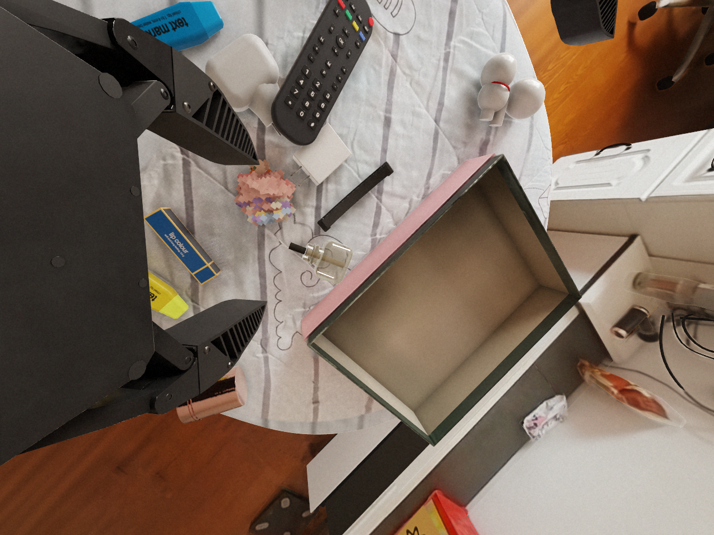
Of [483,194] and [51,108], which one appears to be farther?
[483,194]

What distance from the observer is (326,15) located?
215mm

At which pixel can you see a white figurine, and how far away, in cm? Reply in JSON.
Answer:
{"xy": [493, 76], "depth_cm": 27.3}

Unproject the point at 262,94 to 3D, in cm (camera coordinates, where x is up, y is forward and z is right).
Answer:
(14.9, 21.7, -8.1)

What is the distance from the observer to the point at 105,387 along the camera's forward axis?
61mm

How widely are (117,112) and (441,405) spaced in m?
0.423

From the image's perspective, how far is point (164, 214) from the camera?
0.750 feet

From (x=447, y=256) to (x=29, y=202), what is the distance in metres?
0.342

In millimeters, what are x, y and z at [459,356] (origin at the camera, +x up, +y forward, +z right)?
(-136, 384, 156)

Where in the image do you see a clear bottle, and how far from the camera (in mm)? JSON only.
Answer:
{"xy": [338, 263], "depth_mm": 273}

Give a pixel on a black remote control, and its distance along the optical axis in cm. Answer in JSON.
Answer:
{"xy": [342, 24], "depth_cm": 22.6}

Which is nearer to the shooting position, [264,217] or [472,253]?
[264,217]

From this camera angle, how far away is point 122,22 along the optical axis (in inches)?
2.91

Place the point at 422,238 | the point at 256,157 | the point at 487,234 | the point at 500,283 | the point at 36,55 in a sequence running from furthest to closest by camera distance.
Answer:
the point at 500,283 → the point at 487,234 → the point at 422,238 → the point at 256,157 → the point at 36,55

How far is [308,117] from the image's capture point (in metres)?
0.229

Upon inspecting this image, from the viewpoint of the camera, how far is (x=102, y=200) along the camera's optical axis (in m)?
0.058

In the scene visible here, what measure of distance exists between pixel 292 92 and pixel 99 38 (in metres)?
0.168

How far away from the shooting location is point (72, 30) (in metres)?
0.064

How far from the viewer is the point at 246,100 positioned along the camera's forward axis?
0.215 meters

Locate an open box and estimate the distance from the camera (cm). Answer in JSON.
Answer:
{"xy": [474, 304], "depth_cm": 36.9}

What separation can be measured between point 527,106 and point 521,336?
0.292m
